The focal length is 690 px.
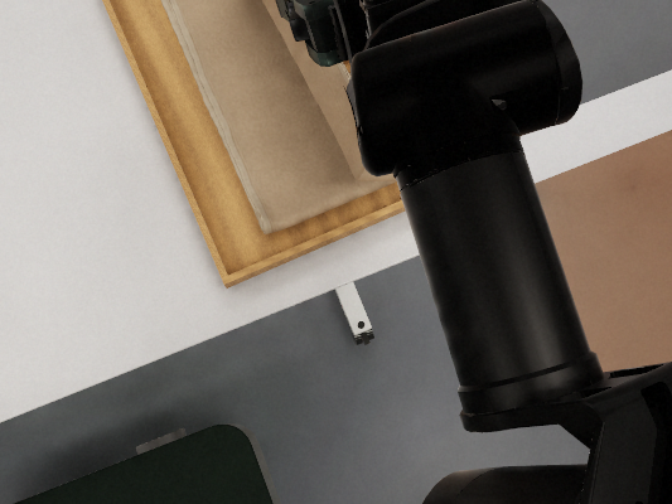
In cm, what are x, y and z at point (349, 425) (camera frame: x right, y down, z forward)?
(3.0, 38.0, 152.5)

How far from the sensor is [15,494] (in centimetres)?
146.6

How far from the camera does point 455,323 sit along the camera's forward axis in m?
0.386

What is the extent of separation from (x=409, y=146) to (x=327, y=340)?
1206mm

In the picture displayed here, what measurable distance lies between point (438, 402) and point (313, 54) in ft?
3.629

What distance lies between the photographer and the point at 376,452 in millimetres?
1512

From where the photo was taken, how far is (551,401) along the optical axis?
1.167 feet

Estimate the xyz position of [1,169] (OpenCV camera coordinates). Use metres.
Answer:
(-0.401, -0.099, 0.820)

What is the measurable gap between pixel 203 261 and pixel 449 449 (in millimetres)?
920

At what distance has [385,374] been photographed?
155.5cm

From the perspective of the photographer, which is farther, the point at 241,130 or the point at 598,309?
the point at 598,309

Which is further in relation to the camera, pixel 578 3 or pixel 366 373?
pixel 578 3

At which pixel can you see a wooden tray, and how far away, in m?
[315,243], 0.791 m

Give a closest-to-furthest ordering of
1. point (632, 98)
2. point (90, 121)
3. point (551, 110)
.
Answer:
1. point (551, 110)
2. point (90, 121)
3. point (632, 98)

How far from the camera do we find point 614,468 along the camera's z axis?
1.022 ft

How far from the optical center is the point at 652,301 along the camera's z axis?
1612 mm

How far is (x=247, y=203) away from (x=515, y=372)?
1.660 feet

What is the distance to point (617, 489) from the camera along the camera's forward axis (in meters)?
0.307
